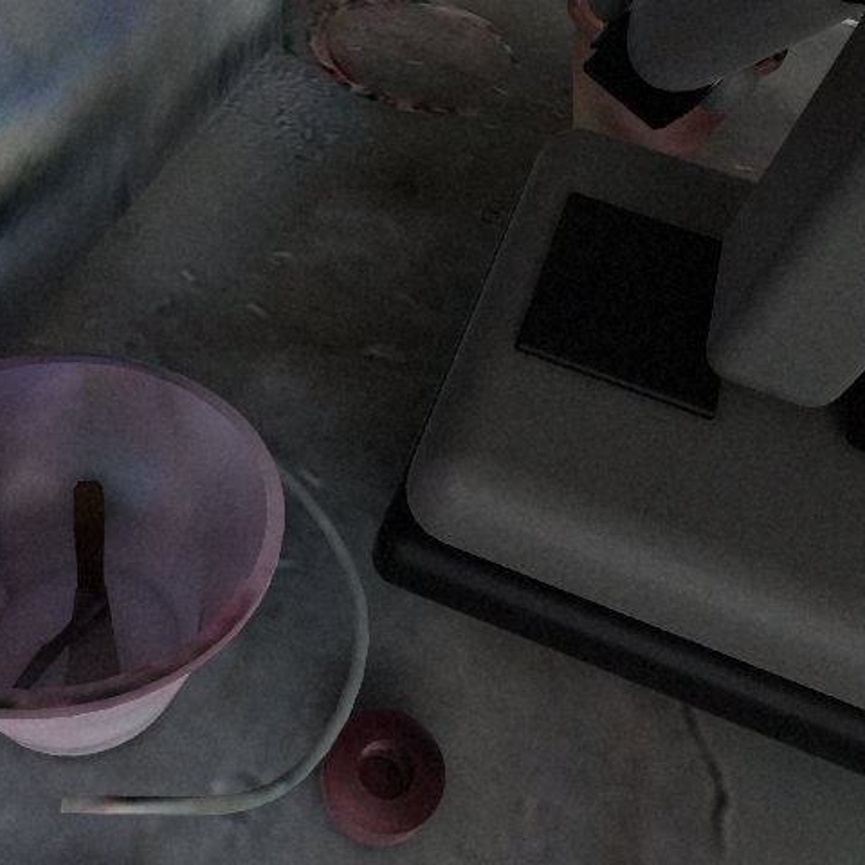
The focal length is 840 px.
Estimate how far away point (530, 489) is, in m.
0.546
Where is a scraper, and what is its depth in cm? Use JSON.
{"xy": [72, 631], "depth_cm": 60.6}
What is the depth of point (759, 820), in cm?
63.8
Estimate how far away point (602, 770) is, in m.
0.646
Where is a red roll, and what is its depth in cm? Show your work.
Pixel: (375, 792)
Endpoints: (348, 835), (417, 721)
Size in pixels = √((417 − 348)² + (835 − 721)²) = 133 px
True size ≈ 9.0 cm
Depth = focal length × true size / size in pixels = 840 × 9.0 / 133 = 56.8 cm
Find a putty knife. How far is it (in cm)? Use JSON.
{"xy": [91, 550], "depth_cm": 62.3}
